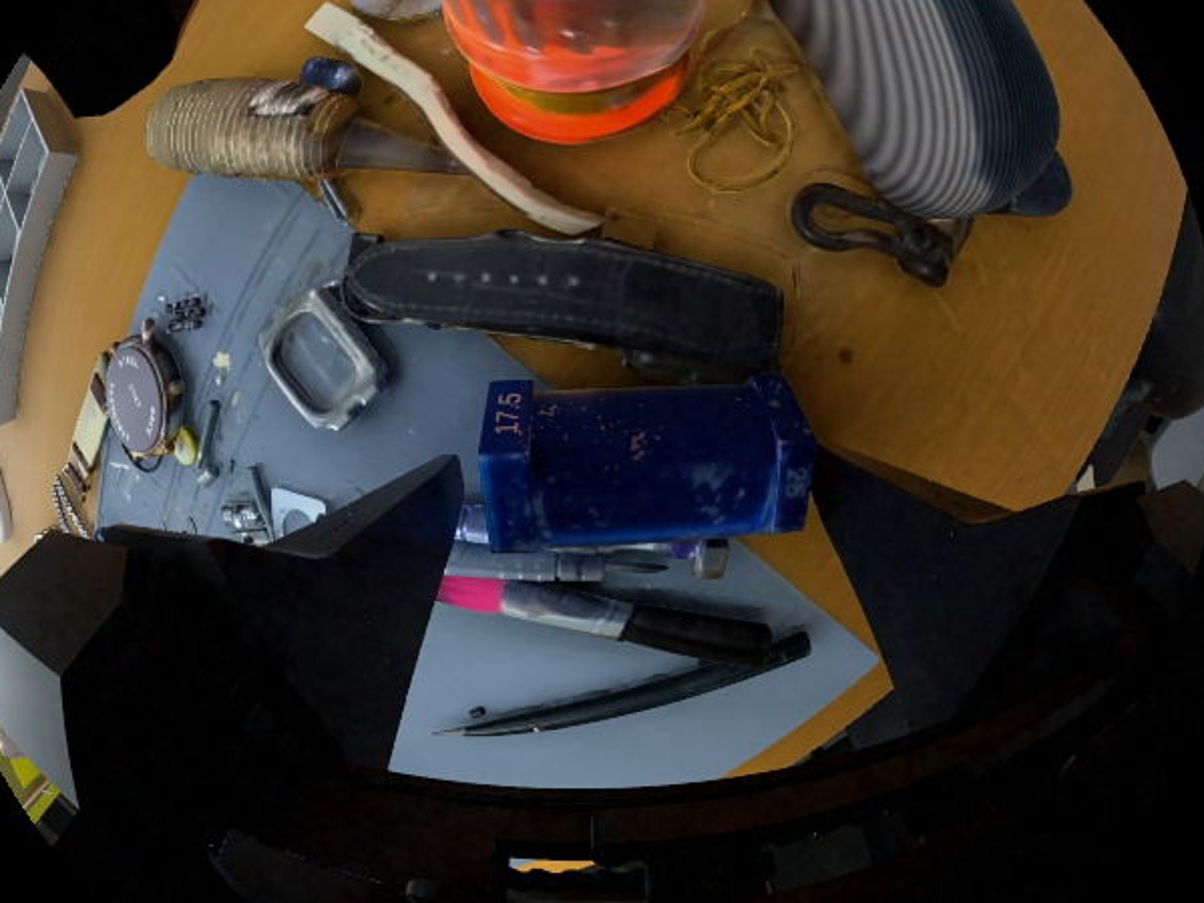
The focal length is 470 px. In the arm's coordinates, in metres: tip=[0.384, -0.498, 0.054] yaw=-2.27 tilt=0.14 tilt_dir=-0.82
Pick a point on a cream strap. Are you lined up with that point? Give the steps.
Cream strap: pixel (511, 188)
Spot straight below the gripper: (632, 444)
Gap right in the image ≈ -0.028 m
Gap up in the image ≈ 0.067 m
Image right, in the arm's axes = (cos(yaw), sin(yaw)) = (cos(-2.27), sin(-2.27)) = (-0.644, -0.765)
Image up, in the arm's axes = (-sin(yaw), cos(yaw)) = (0.765, -0.644)
Move = gap right × image right + gap up × image up = -0.028 × (-0.644, -0.765) + 0.067 × (0.765, -0.644) = (0.069, -0.022) m
New position = tip + move = (0.384, -0.498) + (0.069, -0.022) = (0.453, -0.520) m
Length of the move = √(0.069² + (-0.022)²) = 0.072 m
Lined up (within 0.02 m)? 0.072 ≥ 0.02, so no
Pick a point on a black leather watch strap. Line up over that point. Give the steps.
Black leather watch strap: pixel (644, 306)
Spot straight below the gripper: (632, 444)
Gap right in the image ≈ 0.003 m
Gap up in the image ≈ 0.037 m
Image right, in the arm's axes = (cos(yaw), sin(yaw)) = (cos(-2.27), sin(-2.27)) = (-0.644, -0.765)
Image up, in the arm's axes = (-sin(yaw), cos(yaw)) = (0.765, -0.644)
Move = gap right × image right + gap up × image up = 0.003 × (-0.644, -0.765) + 0.037 × (0.765, -0.644) = (0.026, -0.026) m
New position = tip + move = (0.384, -0.498) + (0.026, -0.026) = (0.410, -0.524) m
Length of the move = √(0.026² + (-0.026)²) = 0.037 m
Lined up before the move (within 0.02 m)? 0.037 ≥ 0.02, so no
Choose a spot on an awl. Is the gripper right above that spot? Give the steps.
Awl: pixel (234, 113)
Spot straight below the gripper: (632, 444)
Gap right in the image ≈ -0.101 m
Gap up in the image ≈ 0.102 m
Image right, in the arm's axes = (cos(yaw), sin(yaw)) = (cos(-2.27), sin(-2.27)) = (-0.644, -0.765)
Image up, in the arm's axes = (-sin(yaw), cos(yaw)) = (0.765, -0.644)
Move = gap right × image right + gap up × image up = -0.101 × (-0.644, -0.765) + 0.102 × (0.765, -0.644) = (0.143, 0.012) m
New position = tip + move = (0.384, -0.498) + (0.143, 0.012) = (0.527, -0.486) m
Length of the move = √(0.143² + 0.012²) = 0.144 m
Lined up (within 0.02 m)? 0.144 ≥ 0.02, so no
